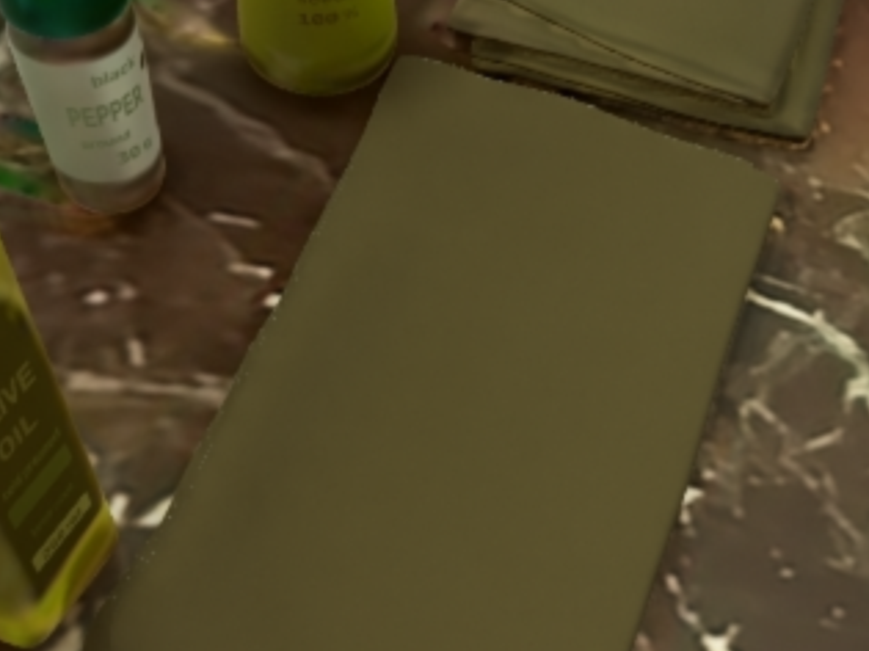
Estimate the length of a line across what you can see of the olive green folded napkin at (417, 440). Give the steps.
Actual size ≈ 13.3 cm
Edges: (234, 380), (672, 524)
Size in pixels = √((672 − 234)² + (524 − 380)²) = 461 px
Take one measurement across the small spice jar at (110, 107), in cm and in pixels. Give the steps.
Actual size ≈ 3.4 cm
Edges: (36, 121), (154, 99)
Size in pixels = √((154 − 36)² + (121 − 99)²) = 120 px
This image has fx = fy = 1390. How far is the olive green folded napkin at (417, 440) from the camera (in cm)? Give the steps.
Distance = focal length × actual size ÷ size in pixels = 1390 × 13.3 ÷ 461 = 40.1 cm
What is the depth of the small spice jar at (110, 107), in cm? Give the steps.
Distance = focal length × actual size ÷ size in pixels = 1390 × 3.4 ÷ 120 = 39.4 cm
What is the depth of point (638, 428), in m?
0.41
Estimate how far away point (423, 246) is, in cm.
44.1
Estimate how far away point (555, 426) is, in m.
0.41
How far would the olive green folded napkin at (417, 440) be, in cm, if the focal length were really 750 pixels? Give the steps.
Distance = focal length × actual size ÷ size in pixels = 750 × 13.3 ÷ 461 = 21.6 cm
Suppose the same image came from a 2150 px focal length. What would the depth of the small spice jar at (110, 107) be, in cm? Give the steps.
Distance = focal length × actual size ÷ size in pixels = 2150 × 3.4 ÷ 120 = 60.9 cm
